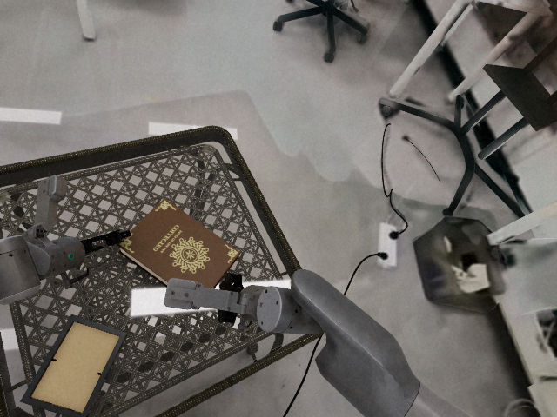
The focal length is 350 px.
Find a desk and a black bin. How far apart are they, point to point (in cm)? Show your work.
Desk: pixel (498, 3), depth ≈ 169.8 cm
Black bin: pixel (470, 279), depth ≈ 157.1 cm
Gap in the image plane ≈ 132.2 cm
Depth gap = 169.8 - 157.1 = 12.7 cm
Distance = √(gap in the image plane² + depth gap²) = √(132.2² + 12.7²) = 132.8 cm
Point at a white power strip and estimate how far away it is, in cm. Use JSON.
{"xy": [390, 259], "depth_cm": 170.1}
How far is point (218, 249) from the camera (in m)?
0.789
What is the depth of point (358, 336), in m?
0.402
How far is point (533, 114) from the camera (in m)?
1.584
